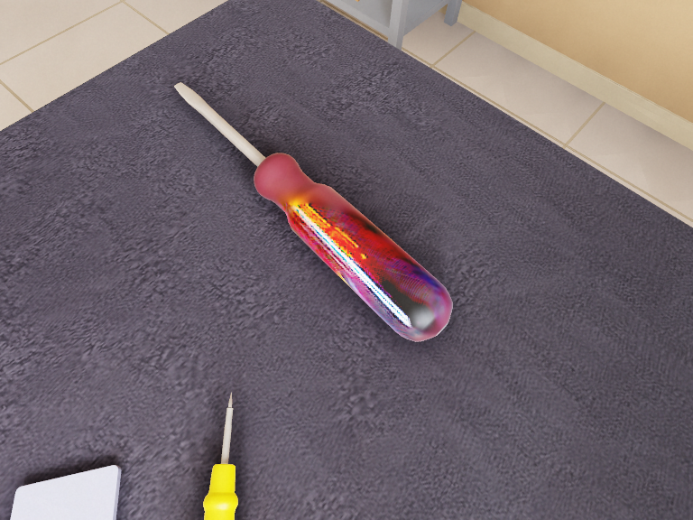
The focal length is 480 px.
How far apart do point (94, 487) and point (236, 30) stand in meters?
0.264

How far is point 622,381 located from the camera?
0.662ft

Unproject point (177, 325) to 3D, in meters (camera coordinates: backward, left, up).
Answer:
(-0.208, 0.074, -0.028)

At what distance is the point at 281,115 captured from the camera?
0.270 metres

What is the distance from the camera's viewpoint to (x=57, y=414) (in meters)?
0.188

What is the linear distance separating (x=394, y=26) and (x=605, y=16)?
0.539m

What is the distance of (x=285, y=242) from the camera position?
0.753ft

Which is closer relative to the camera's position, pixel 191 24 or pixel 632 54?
pixel 191 24

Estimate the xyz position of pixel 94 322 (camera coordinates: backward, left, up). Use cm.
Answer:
(-20.7, 10.9, -2.7)

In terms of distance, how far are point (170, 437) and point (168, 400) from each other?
0.015m

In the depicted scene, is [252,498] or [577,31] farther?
[577,31]

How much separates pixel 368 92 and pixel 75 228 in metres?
0.174

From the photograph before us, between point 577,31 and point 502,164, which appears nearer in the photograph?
point 502,164

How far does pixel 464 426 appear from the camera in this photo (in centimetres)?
19.1

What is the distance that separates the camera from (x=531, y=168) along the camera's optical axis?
0.257 m

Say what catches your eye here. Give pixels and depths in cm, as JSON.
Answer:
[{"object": "yellow screwdriver", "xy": [222, 491], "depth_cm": 16.6}]

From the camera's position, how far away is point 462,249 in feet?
0.757

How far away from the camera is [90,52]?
1.402 meters
